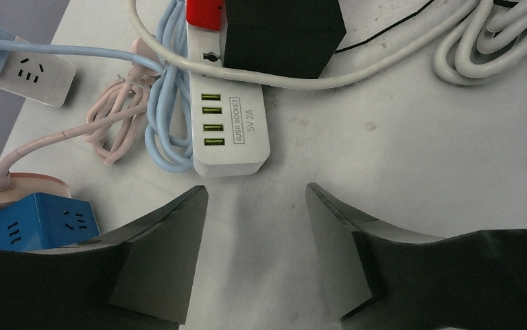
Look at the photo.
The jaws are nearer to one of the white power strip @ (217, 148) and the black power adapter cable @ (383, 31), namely the white power strip.
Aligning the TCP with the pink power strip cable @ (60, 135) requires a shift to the left.
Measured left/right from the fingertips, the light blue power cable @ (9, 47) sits 19 centimetres to the left.
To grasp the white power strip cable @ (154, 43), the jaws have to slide left.
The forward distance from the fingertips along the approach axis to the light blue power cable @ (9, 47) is 11 centimetres.
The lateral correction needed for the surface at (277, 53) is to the right.
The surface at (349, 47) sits 12 centimetres from the gripper's fingertips.
